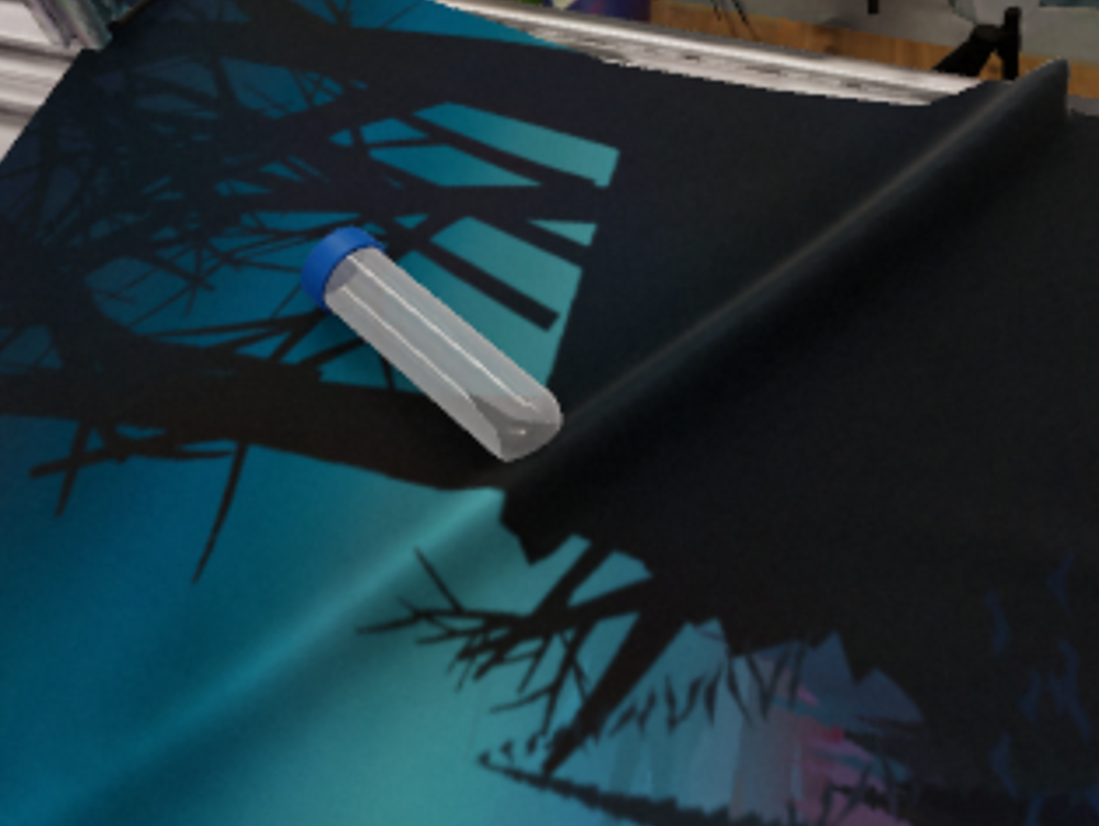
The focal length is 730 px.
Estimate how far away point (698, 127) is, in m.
0.33
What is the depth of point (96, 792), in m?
0.19
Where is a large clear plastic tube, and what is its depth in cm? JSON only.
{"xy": [495, 421], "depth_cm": 23.1}
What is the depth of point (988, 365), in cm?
27.1
